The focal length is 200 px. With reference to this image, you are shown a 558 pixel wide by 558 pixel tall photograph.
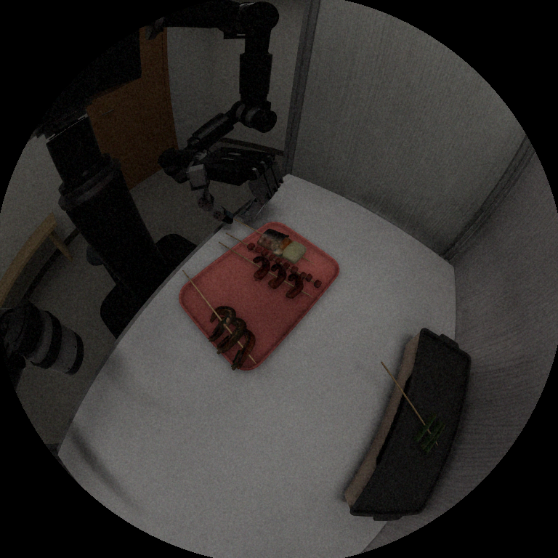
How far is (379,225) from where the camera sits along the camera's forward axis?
545mm

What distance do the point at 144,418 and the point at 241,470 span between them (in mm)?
191

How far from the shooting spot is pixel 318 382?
0.31 metres

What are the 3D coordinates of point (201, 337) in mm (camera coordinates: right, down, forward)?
(-140, 106, 328)

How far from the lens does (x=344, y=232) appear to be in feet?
1.65

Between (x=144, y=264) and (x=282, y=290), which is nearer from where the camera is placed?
(x=282, y=290)

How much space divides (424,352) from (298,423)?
0.26 m

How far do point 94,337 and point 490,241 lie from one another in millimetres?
2041

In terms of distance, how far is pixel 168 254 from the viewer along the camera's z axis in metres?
0.82

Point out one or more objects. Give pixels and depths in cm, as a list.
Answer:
- black griddle (423, 375): 26.1 cm
- dark red skewer (266, 267): 39.4 cm
- green bean skewer (428, 445): 18.5 cm
- brown shrimp skewer (221, 327): 32.3 cm

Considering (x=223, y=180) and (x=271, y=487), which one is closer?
(x=271, y=487)

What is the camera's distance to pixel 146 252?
0.43 metres

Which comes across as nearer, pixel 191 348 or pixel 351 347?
pixel 191 348

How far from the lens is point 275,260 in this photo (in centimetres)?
41.3

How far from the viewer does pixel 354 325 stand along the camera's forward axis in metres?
0.37

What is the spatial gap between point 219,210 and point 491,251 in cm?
75.2

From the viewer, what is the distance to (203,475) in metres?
0.19

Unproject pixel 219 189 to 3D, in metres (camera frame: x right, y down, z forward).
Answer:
(-0.588, -0.873, 1.744)
